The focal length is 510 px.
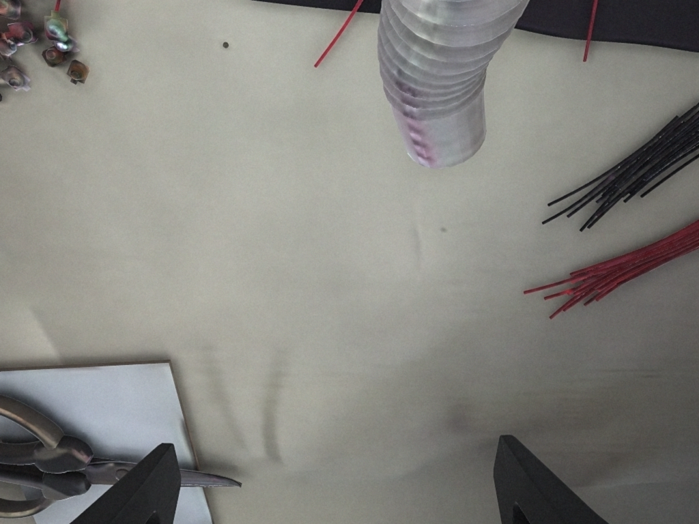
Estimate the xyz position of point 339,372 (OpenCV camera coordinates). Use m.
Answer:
(-0.005, 0.053, 0.245)

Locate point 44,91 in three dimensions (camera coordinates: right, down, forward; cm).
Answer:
(-11.6, -6.5, 19.5)

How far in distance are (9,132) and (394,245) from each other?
6.29 inches

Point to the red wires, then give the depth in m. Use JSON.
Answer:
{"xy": [646, 258], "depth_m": 0.219}

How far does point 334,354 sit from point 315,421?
0.133 ft

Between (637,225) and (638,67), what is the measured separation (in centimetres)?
6.5

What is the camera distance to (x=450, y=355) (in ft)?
0.794

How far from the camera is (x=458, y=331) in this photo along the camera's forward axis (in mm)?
237

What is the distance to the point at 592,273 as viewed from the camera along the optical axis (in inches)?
8.85

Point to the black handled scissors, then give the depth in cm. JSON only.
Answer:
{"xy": [69, 469], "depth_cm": 24.8}

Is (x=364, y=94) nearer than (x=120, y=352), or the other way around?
(x=364, y=94)

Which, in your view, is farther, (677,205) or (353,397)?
(353,397)

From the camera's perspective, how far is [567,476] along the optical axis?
10.69 inches

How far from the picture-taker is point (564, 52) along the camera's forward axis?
192 mm

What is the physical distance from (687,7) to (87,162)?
0.769ft

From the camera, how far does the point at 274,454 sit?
0.862 ft

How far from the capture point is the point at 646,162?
206 millimetres

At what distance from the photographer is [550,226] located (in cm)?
21.8

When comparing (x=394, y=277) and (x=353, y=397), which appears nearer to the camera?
(x=394, y=277)
